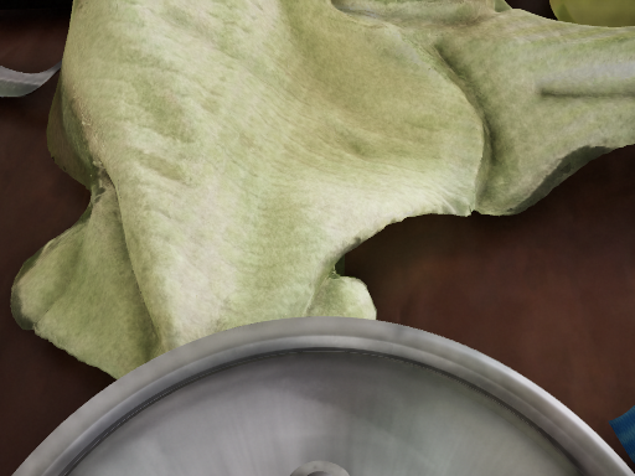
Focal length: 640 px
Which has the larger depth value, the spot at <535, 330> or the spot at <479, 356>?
the spot at <535, 330>
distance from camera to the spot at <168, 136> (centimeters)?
roughly 25.8 cm
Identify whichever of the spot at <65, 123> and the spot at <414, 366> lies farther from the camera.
the spot at <65, 123>
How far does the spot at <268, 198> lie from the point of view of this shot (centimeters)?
roughly 26.2 cm
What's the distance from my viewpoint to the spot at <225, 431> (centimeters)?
roughly 17.5 cm
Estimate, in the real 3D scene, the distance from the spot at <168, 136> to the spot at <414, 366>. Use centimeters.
roughly 13.8 cm
